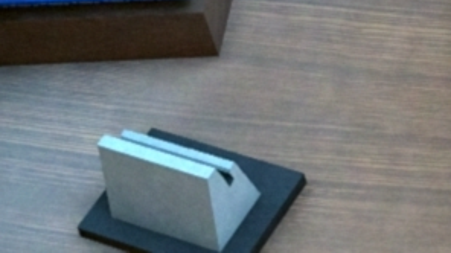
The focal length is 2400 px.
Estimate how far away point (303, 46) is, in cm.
163.3
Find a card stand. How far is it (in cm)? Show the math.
Position in the image: (246, 209)
Opposite edges: (103, 179), (274, 230)
Size in the image = √((274 - 103)² + (230 - 179)²) = 178 px
Actual size ≈ 11.3 cm
Depth = focal length × actual size / size in the image = 2400 × 11.3 / 178 = 152.4 cm
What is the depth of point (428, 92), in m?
1.583
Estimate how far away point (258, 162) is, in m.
1.549
